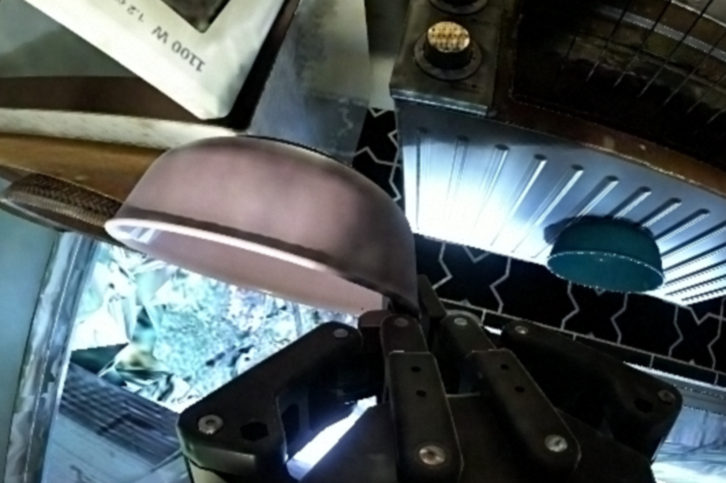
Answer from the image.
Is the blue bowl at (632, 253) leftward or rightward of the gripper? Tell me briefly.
The blue bowl at (632, 253)? right.
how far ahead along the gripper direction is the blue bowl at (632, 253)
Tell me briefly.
Looks like 113 mm.
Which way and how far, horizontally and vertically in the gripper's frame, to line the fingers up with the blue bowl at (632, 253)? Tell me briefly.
Go 213 mm right and 17 mm down.
